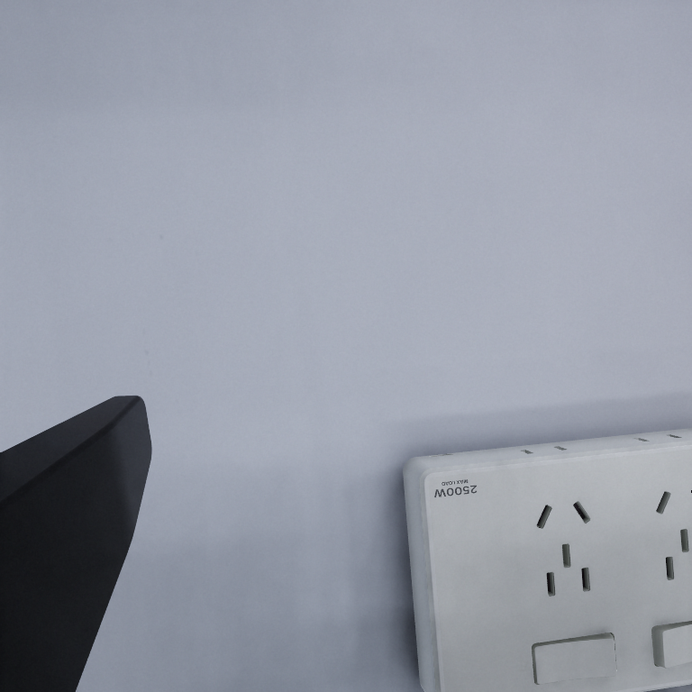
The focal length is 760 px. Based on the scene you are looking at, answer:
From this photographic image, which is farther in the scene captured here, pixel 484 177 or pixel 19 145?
pixel 484 177

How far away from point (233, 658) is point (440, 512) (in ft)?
0.297

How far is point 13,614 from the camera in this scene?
7.8cm

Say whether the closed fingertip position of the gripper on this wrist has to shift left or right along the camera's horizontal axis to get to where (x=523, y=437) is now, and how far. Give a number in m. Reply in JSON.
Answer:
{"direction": "right", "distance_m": 0.053}

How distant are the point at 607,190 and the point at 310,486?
0.514ft

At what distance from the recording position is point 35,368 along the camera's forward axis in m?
0.258

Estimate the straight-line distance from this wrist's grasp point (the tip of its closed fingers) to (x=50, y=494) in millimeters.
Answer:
55

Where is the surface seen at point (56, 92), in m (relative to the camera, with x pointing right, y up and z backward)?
(-0.099, 0.086, -0.259)

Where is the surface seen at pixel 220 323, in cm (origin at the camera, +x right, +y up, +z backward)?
(-4.4, 0.8, -26.7)

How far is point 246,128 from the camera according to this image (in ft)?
0.882

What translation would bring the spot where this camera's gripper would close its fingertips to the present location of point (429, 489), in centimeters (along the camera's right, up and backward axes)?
(1.4, -3.6, -13.7)

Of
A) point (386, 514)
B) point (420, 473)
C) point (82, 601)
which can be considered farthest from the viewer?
point (386, 514)

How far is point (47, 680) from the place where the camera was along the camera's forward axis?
84mm

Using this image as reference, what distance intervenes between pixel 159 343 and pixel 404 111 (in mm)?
121

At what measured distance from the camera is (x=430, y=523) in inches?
9.93

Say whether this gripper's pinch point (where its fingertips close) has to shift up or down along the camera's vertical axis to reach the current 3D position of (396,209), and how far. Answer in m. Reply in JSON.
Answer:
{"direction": "up", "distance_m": 0.061}

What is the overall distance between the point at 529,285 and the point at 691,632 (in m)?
0.134

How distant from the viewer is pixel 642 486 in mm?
263

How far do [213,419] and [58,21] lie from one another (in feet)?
0.479

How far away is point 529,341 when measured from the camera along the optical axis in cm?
28.3

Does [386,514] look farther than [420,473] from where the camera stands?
Yes

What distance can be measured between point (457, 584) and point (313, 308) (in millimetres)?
106

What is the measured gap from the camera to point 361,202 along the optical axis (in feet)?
0.901

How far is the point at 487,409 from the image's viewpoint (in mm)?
281

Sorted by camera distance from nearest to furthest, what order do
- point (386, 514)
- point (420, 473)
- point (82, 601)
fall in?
point (82, 601) → point (420, 473) → point (386, 514)

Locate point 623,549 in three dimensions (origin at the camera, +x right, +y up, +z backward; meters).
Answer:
(0.096, -0.070, -0.262)
